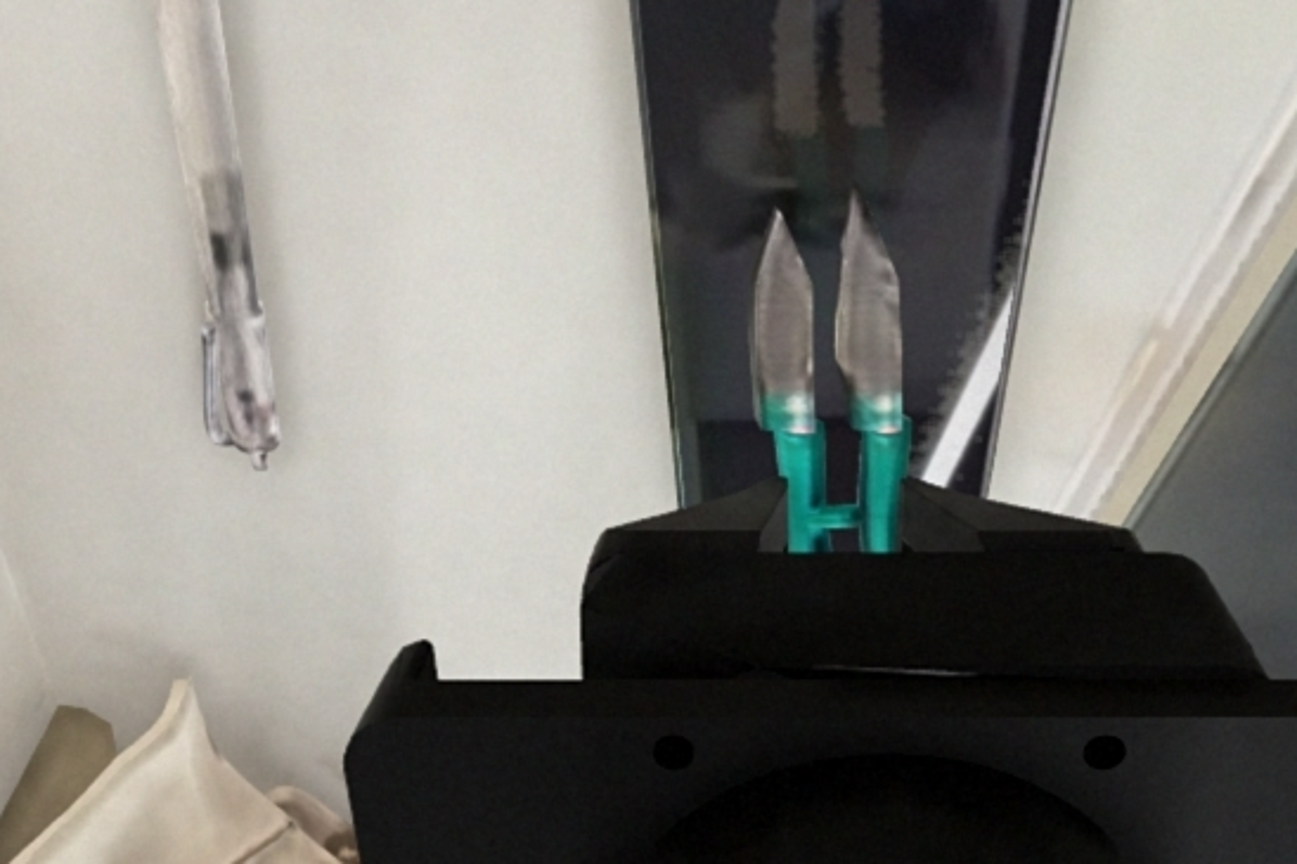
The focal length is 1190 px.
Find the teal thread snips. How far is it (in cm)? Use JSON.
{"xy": [860, 247], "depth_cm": 17.3}
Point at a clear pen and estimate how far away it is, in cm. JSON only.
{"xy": [235, 368], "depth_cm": 26.5}
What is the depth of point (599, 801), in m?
0.113
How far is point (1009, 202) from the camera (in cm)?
22.6
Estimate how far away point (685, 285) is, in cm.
24.2
